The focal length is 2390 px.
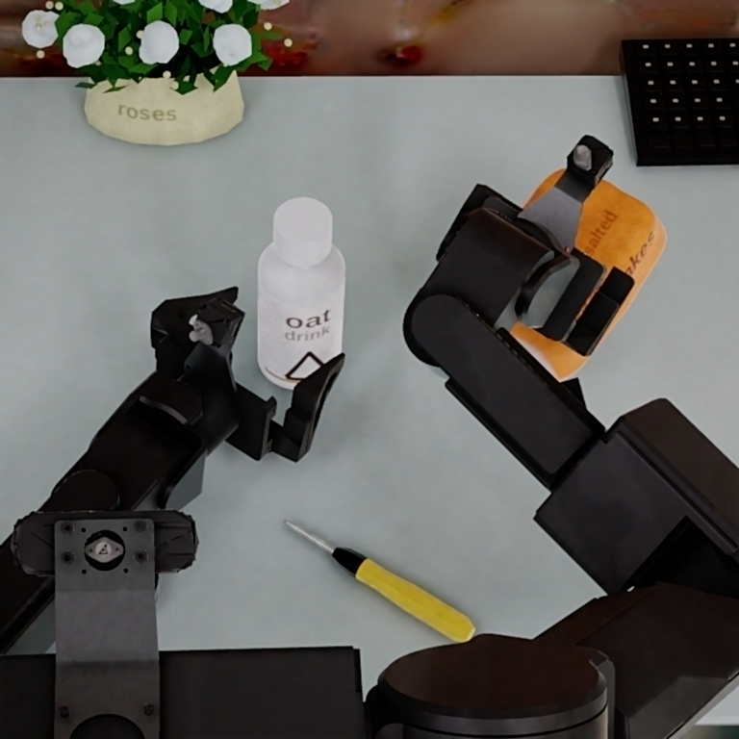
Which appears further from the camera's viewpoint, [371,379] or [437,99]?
[437,99]

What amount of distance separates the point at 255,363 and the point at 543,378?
357 mm

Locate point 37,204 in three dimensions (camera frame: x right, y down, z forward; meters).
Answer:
(-0.274, -0.136, 1.965)

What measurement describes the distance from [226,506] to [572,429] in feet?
1.12

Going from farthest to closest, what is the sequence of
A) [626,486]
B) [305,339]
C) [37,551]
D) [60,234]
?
[60,234], [305,339], [626,486], [37,551]

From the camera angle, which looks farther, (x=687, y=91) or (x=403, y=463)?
(x=687, y=91)

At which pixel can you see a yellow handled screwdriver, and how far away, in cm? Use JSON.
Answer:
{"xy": [374, 573], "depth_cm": 176.1}

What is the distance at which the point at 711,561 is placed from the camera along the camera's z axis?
5.007 feet

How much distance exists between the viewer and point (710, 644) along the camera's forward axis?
4.682ft

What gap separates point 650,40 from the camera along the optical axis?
206.9 centimetres

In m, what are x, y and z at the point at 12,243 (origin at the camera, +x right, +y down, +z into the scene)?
(-0.291, -0.102, 1.941)

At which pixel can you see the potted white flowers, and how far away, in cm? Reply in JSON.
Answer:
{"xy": [142, 74], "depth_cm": 194.5}

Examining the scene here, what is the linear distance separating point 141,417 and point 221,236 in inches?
9.81

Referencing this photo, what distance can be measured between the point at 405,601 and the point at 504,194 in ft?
1.33

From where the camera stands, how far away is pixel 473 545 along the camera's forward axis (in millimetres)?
1797

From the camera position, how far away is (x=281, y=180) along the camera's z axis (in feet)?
6.53

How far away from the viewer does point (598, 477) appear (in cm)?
155.7

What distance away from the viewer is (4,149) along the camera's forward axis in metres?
2.00

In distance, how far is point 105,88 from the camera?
1.97m
